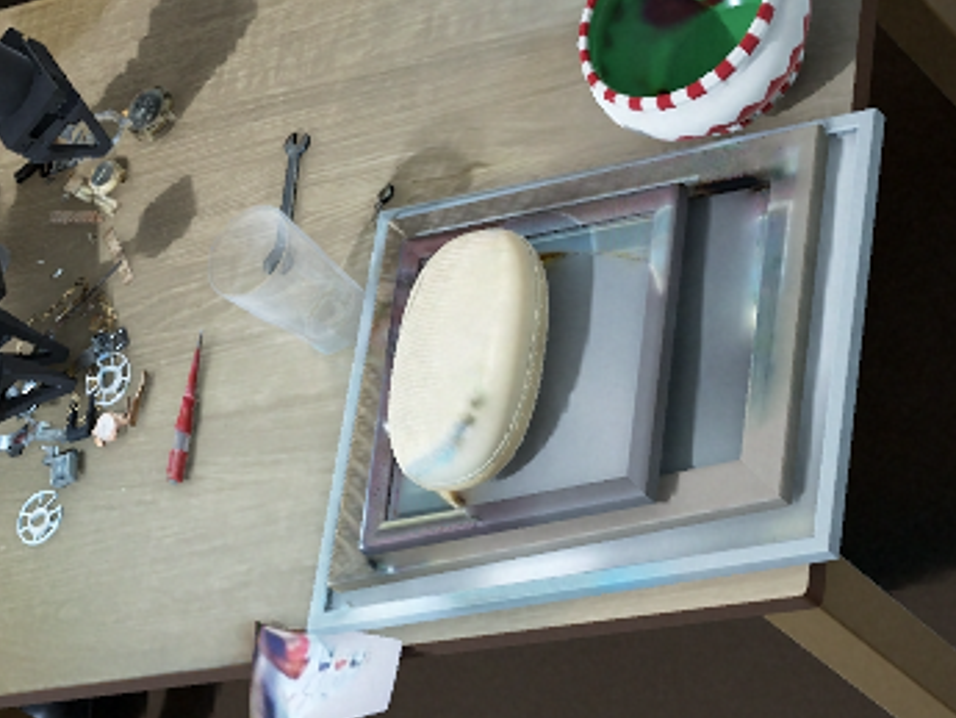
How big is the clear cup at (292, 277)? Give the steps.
True span ≈ 12.6 cm
Opposite edges: (219, 233), (360, 318)
Span in pixels = √((360 - 219)² + (318 - 233)²) = 165 px
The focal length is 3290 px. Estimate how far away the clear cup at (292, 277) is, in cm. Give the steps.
Distance = focal length × true span / span in pixels = 3290 × 12.6 / 165 = 251.2 cm
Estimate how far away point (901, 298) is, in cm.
277.3
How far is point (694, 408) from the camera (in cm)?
227.1
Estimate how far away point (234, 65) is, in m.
2.754
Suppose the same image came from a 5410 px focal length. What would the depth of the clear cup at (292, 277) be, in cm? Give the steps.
Distance = focal length × true span / span in pixels = 5410 × 12.6 / 165 = 413.1 cm
